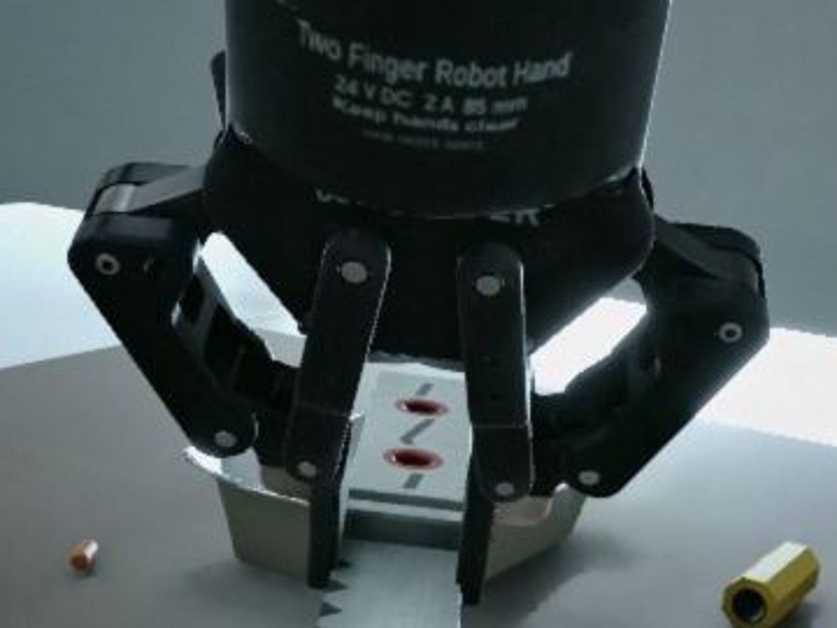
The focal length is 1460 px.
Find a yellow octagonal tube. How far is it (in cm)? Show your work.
Location: (742, 610)
Edges: (753, 565), (789, 611)
Span in pixels = sqrt((789 - 753)^2 + (611 - 565)^2) = 58 px
Physical span ≈ 2.7 cm
Distance = focal length * physical span / span in pixels = 1460 * 2.7 / 58 = 68.0 cm
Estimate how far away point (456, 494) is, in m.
0.363
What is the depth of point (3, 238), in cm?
157.5
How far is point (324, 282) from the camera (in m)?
0.269
